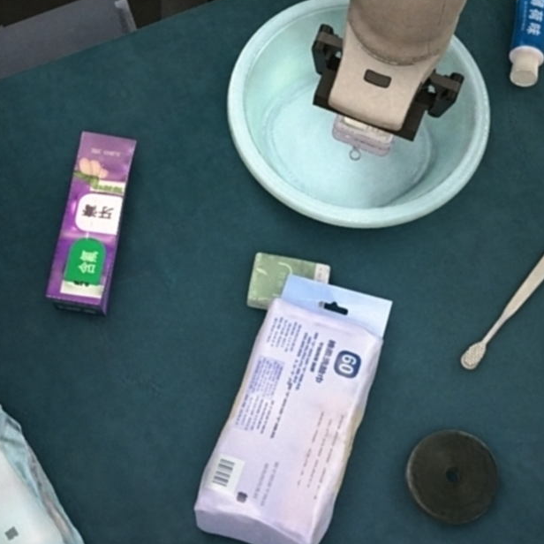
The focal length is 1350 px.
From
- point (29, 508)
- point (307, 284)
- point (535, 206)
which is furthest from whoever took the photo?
point (535, 206)

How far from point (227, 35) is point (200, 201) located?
0.660 ft

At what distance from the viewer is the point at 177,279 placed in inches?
52.93

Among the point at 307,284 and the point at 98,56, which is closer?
the point at 307,284

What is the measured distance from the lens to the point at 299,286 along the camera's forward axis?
131.1 cm

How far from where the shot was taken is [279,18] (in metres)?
1.371

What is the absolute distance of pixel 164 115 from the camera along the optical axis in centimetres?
141.5

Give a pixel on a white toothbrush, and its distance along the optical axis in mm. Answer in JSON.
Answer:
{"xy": [534, 281], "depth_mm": 1361}

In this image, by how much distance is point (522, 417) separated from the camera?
4.310 ft

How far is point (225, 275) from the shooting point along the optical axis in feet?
4.428

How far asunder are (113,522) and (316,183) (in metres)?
0.402

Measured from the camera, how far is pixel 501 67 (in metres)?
1.466

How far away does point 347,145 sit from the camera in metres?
1.410

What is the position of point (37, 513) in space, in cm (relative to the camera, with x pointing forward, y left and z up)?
(119.2, 20.7, -21.3)

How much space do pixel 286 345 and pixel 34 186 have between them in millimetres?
326

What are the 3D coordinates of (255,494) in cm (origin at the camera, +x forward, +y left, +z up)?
(118.2, 1.4, -19.5)

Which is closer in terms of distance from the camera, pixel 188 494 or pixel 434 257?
pixel 188 494

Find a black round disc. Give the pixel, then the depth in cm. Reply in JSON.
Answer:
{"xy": [470, 454], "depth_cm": 127.8}

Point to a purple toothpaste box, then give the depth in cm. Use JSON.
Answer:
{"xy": [89, 283], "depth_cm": 128.8}

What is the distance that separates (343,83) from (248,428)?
329 mm
